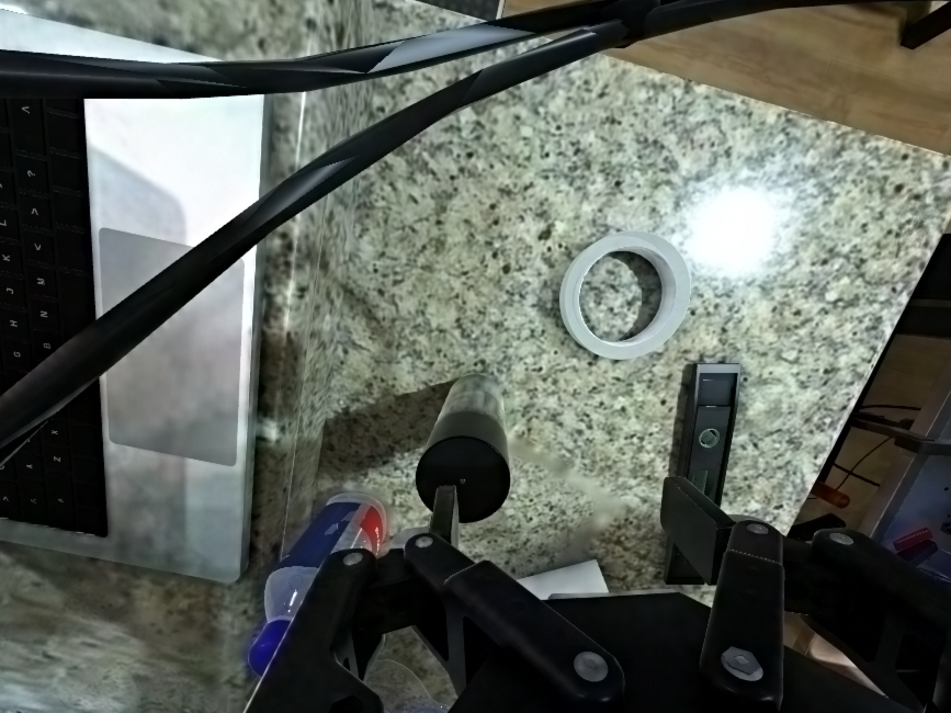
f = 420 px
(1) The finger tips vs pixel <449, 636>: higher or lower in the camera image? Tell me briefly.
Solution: In the camera image, the finger tips appear higher than pixel <449, 636>.
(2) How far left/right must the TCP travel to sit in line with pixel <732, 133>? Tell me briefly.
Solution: Looks like 16.9 cm to the right.
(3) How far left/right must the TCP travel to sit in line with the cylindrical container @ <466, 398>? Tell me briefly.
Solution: Looks like 3.8 cm to the left.
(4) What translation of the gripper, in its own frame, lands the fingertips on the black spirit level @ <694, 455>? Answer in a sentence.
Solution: Shift 17.0 cm to the right, 6.4 cm down and 20.1 cm forward.
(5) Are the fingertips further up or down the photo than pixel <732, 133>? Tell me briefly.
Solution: In the photo, the fingertips appear further down.
